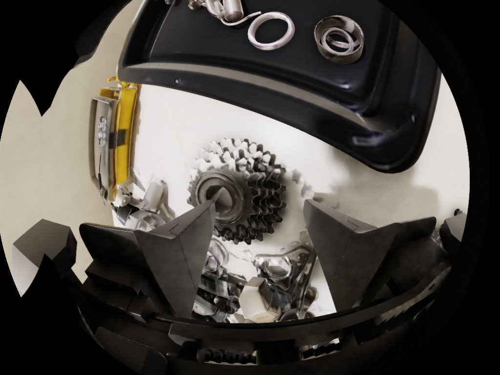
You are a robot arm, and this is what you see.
end effector lateral offset to the grey freewheel cassette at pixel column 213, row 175: Left by 3.2 centimetres
end effector lateral offset to the metal ring at pixel column 290, row 27: Right by 2.3 centimetres
end effector lateral offset to the parts box at pixel column 112, row 150: Left by 18.2 centimetres
end effector lateral offset to pixel column 120, row 145: Left by 18.0 centimetres
